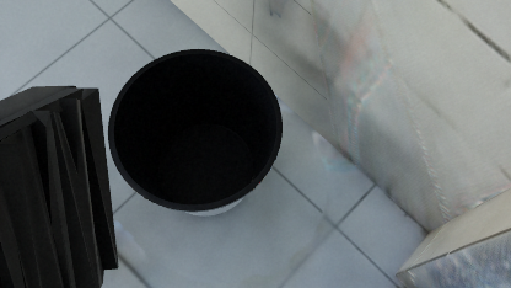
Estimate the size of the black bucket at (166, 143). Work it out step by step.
Real span ≈ 31.1 cm
Edge pixels: (135, 191), (255, 70)
Apparent span = √((255 - 135)² + (191 - 70)²) = 170 px
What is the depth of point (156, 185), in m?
1.231
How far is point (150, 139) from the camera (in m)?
1.225
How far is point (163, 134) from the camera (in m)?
1.280
